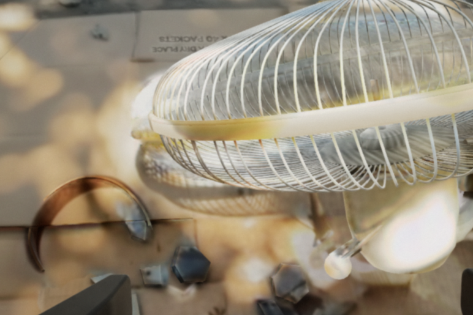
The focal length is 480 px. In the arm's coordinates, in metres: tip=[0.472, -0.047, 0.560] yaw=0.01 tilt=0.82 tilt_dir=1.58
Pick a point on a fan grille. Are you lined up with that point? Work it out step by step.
Fan grille: at (401, 182)
Where the gripper would land, going straight down: below the image
Offset right in the image ≈ 0.141 m
Offset up in the image ≈ 0.201 m
Image right, in the arm's axes = (cos(yaw), sin(yaw)) = (cos(0.01), sin(0.01)) = (1.000, 0.010)
Image up, in the arm's axes = (-sin(yaw), cos(yaw)) = (-0.010, 1.000)
Move = offset right · image right + offset up · image up = 0.141 · (1.000, 0.010) + 0.201 · (-0.010, 1.000) = (0.139, 0.202) m
New position = tip + move = (0.472, -0.047) + (0.139, 0.202) = (0.611, 0.155) m
Distance to move = √(0.139² + 0.202²) = 0.245 m
Lined up (within 0.02 m)? 0.245 ≥ 0.02, so no
